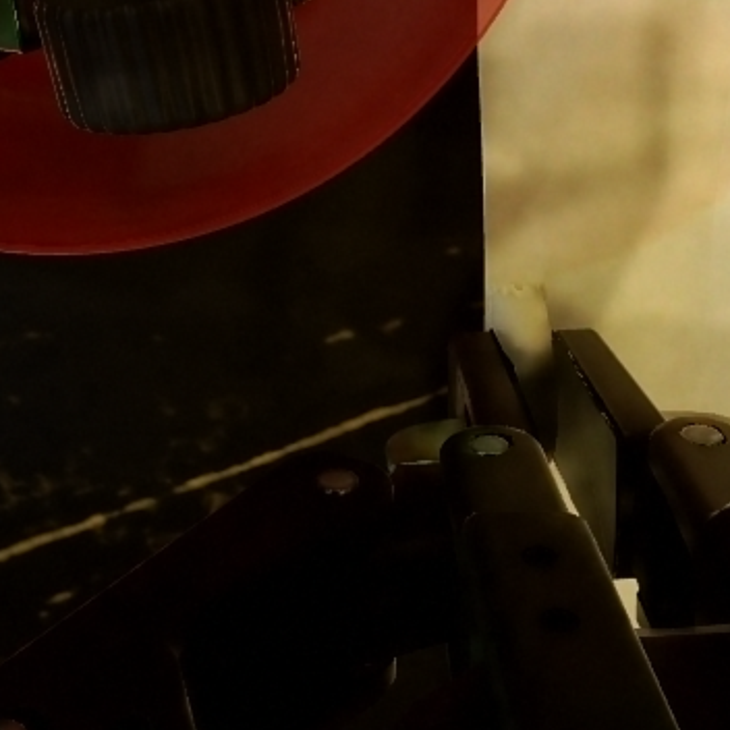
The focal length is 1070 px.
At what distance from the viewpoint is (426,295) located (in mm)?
185

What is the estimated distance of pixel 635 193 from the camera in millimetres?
173

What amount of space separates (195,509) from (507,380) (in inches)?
3.00

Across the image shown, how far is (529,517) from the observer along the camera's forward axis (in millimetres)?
101

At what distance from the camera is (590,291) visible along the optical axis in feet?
0.57

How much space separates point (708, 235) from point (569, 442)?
4.8 cm

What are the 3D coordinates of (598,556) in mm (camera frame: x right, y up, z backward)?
(20, -17, -96)

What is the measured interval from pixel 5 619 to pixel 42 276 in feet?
0.23

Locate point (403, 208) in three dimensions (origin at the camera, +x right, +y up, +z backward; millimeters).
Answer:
(6, 26, -179)

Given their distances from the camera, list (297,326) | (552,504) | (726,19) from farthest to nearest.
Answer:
1. (297,326)
2. (726,19)
3. (552,504)

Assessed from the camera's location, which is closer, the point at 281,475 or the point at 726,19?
the point at 281,475

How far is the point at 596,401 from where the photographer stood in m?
0.15

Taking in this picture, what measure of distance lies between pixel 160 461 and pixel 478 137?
8.1 centimetres

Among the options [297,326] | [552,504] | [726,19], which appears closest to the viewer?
[552,504]

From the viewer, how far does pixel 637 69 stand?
165 millimetres

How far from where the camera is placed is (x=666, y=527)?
127mm

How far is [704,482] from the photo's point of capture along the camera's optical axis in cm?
11.5

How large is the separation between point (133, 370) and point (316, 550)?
0.286ft

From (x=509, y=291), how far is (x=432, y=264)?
0.02 m

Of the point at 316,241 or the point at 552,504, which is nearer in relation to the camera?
the point at 552,504

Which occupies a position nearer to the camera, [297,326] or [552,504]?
[552,504]

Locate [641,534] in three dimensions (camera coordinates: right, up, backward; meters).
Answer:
(0.034, -0.020, -0.134)

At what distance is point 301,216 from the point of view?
178 mm
